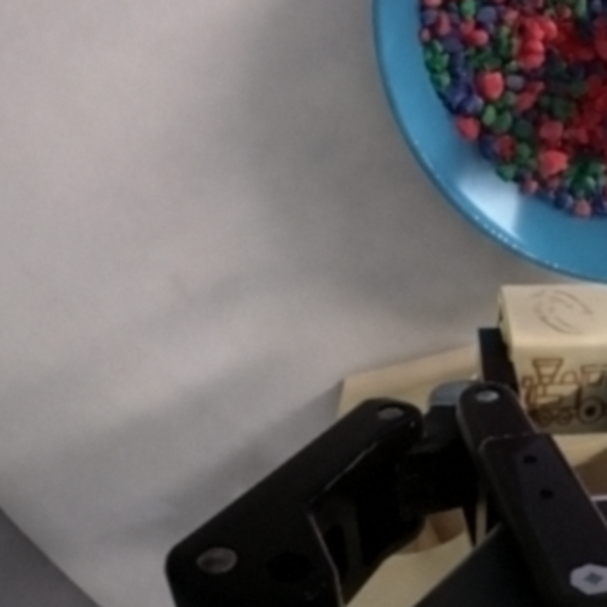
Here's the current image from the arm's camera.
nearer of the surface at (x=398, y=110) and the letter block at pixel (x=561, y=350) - The letter block at pixel (x=561, y=350).
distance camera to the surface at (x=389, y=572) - 0.198 meters.
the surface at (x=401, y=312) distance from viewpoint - 0.293 meters.
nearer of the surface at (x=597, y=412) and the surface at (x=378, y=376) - The surface at (x=597, y=412).
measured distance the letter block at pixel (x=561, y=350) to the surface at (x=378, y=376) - 0.172 meters.
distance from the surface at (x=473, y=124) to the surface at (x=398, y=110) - 0.035 meters.
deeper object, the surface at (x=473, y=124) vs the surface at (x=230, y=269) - The surface at (x=230, y=269).
